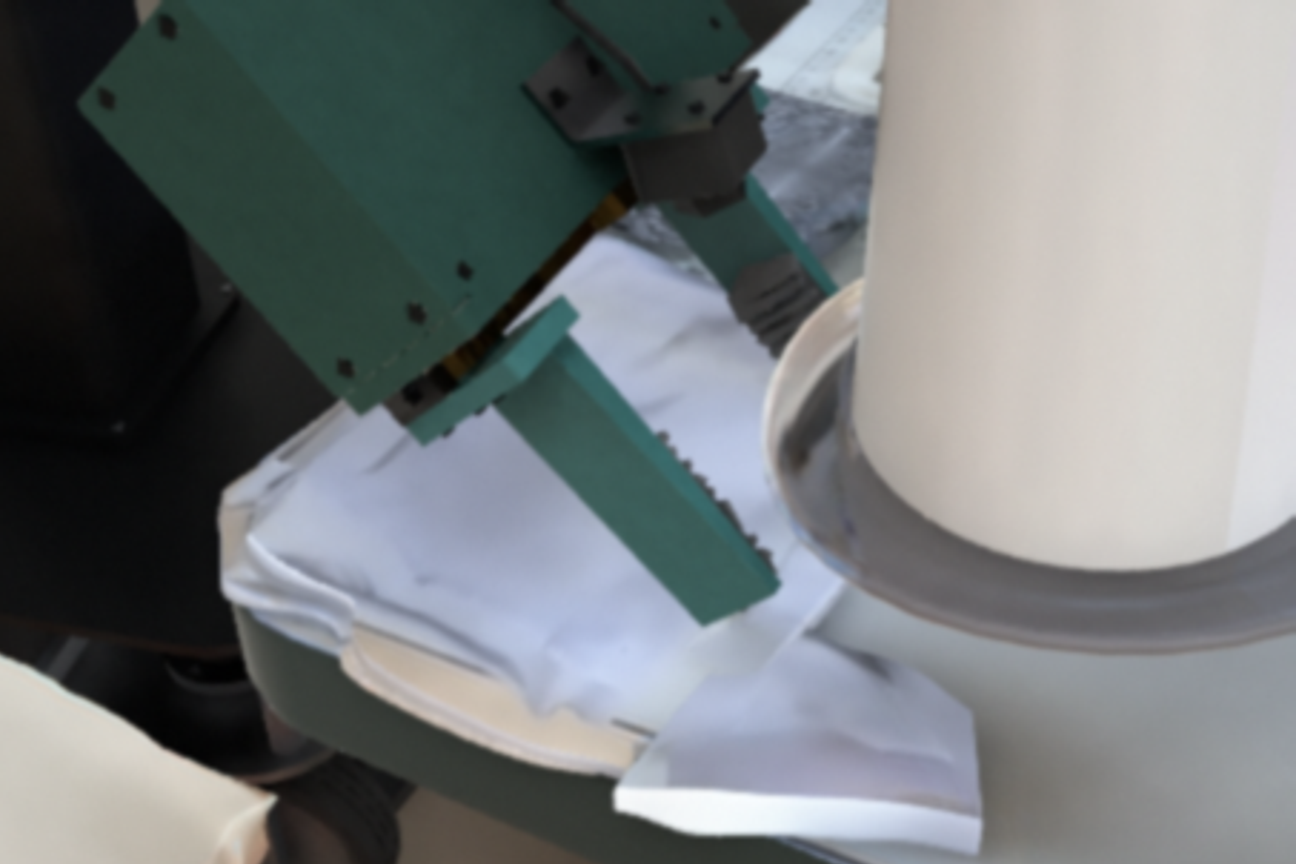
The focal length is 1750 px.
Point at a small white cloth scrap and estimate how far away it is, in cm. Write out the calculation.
Location: (788, 739)
Endpoints: (664, 724), (975, 747)
Size in the image = √((975 - 664)² + (747 - 724)²) = 312 px
Real size ≈ 7.5 cm
Distance = focal length · real size / size in the image = 1750 · 7.5 / 312 = 42.1 cm
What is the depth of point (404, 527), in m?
0.494
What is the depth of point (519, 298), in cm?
38.4
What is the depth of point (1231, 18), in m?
0.229
